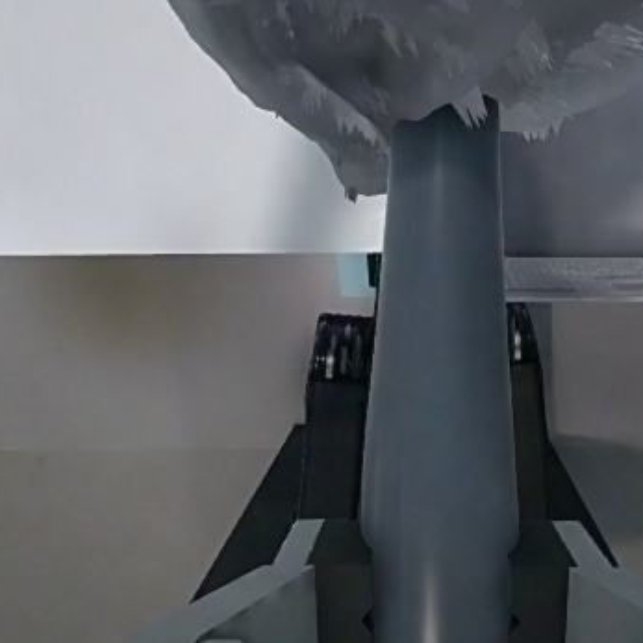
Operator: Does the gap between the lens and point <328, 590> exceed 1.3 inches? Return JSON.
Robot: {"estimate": true}
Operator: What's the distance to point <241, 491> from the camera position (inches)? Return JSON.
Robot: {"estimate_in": 52.7}
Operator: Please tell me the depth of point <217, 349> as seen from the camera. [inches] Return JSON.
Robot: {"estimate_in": 49.7}
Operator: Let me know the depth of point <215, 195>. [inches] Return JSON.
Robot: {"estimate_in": 15.6}
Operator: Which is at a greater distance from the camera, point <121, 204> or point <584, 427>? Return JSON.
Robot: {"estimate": "point <584, 427>"}
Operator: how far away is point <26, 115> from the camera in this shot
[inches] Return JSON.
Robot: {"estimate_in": 16.3}
